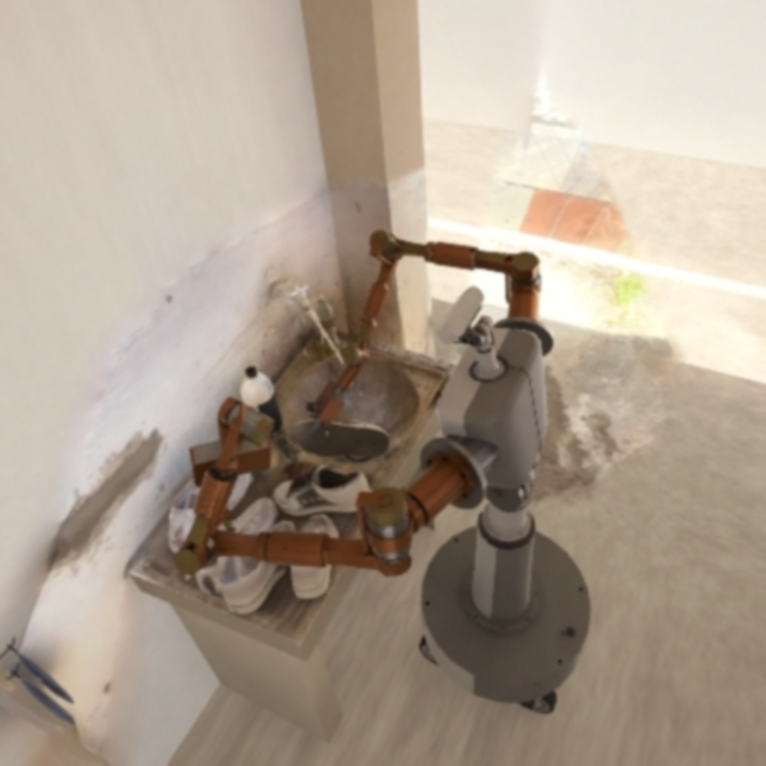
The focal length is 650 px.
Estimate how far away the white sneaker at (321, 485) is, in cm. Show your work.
Real size ≈ 13.2 cm
Edges: (320, 465), (323, 512)
Size in pixels = √((323 - 320)² + (512 - 465)²) = 47 px
Depth = focal length · real size / size in pixels = 650 · 13.2 / 47 = 182.6 cm
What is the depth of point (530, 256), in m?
1.738
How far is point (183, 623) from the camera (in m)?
1.958
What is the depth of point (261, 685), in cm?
202.7
